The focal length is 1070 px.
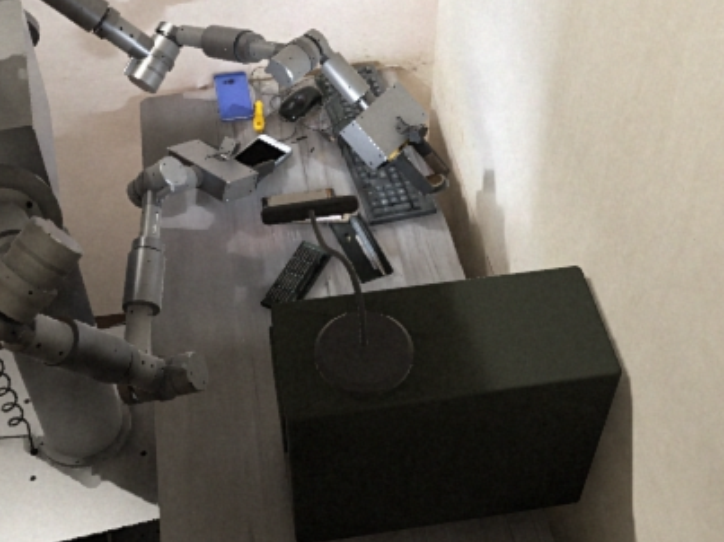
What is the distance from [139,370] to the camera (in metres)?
1.493

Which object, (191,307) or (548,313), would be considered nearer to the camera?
(548,313)

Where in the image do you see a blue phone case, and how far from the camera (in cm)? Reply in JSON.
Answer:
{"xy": [230, 99], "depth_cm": 219.4}

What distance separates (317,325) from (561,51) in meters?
0.503

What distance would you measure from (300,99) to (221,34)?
1.074 ft

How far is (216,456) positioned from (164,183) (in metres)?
0.445

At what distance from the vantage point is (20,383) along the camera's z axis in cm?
228.6

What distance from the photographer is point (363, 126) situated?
1723 millimetres

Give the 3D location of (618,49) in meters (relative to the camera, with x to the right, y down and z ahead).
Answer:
(0.302, -0.261, 1.253)

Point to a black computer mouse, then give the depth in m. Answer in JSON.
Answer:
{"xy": [302, 99], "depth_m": 2.145}

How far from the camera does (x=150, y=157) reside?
6.839 ft

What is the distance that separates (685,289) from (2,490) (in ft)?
4.890

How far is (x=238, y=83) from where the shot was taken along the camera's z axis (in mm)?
2227

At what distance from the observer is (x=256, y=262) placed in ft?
6.273

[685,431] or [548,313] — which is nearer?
[685,431]

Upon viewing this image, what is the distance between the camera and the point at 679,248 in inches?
45.40

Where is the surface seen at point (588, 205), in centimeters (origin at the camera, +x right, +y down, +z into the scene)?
(30.3, -8.8, 143.0)

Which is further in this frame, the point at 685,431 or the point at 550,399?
the point at 550,399

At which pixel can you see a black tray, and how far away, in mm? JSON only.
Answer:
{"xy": [363, 266], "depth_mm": 1906}

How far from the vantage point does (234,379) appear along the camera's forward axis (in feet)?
5.742
